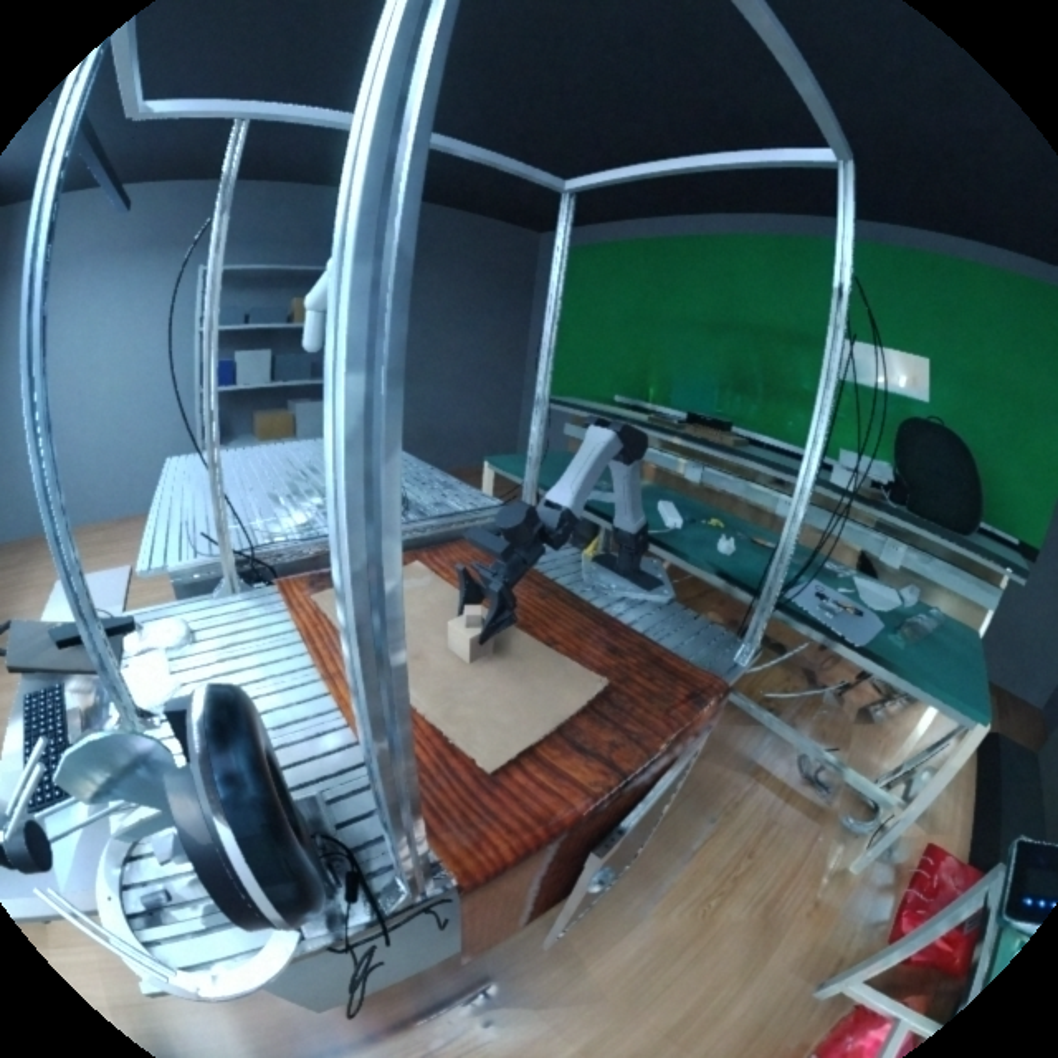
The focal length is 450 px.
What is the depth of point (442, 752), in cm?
57.4
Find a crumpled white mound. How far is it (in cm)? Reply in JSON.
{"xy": [167, 637], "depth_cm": 63.8}
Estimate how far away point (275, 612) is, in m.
0.821
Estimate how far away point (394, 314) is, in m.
0.170
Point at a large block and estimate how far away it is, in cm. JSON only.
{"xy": [470, 643], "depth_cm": 74.1}
